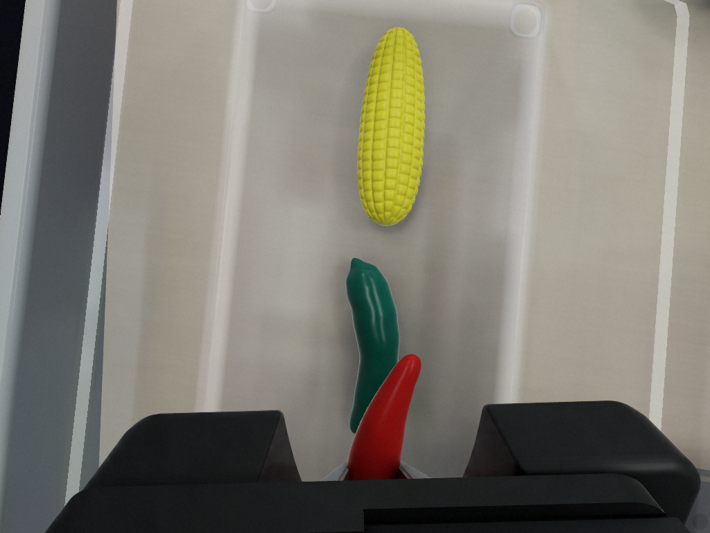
### Guess how far the red toy chili pepper located at <384, 434> is from the lens.
[A] 0.428 metres
[B] 0.230 metres
[C] 0.124 metres
[C]

### Guess how far the spot at <568, 426> is from the lens.
[A] 0.094 metres
[B] 0.044 metres
[B]

### Guess how far the yellow toy corn located at <399, 130> is from the lens.
[A] 0.159 metres
[B] 0.261 metres
[A]

### Guess how far the spot at <549, 449> is from the lens.
[A] 0.019 metres
[B] 0.041 metres
[B]

### Guess how far the spot at <513, 504> is from the lens.
[A] 0.068 metres
[B] 0.137 metres
[C] 0.034 metres
[C]

### Guess how far the spot at <371, 420> is from the lens.
[A] 0.253 metres
[B] 0.061 metres
[C] 0.030 metres
[D] 0.125 metres
[D]

### Does the spot at <384, 298> fall at a range of less than 0.09 metres from the camera?
[A] No
[B] Yes
[A]

